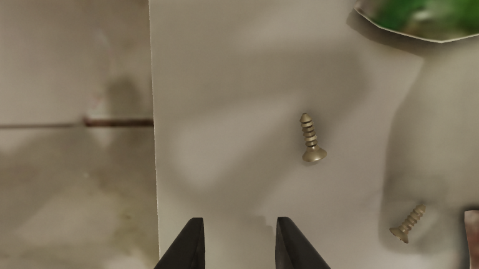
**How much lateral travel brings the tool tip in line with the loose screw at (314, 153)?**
right by 2.3 cm

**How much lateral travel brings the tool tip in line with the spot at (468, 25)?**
right by 6.0 cm

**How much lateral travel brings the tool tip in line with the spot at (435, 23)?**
right by 5.3 cm

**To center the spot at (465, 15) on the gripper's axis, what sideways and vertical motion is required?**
right by 5.8 cm, then up by 4.8 cm

